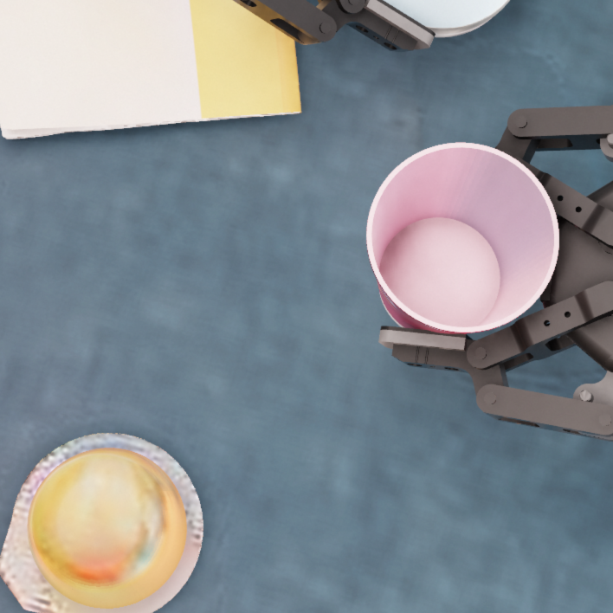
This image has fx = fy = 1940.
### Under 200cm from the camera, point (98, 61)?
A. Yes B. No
A. Yes

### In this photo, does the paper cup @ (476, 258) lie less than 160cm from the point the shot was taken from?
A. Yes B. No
A. Yes

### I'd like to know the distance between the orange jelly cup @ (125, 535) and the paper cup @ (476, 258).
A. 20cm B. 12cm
A. 20cm

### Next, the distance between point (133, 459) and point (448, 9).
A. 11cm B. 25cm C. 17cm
B. 25cm

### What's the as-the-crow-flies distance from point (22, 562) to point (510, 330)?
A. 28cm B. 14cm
A. 28cm

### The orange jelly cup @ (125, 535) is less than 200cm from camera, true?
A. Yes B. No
A. Yes

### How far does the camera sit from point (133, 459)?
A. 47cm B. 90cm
B. 90cm

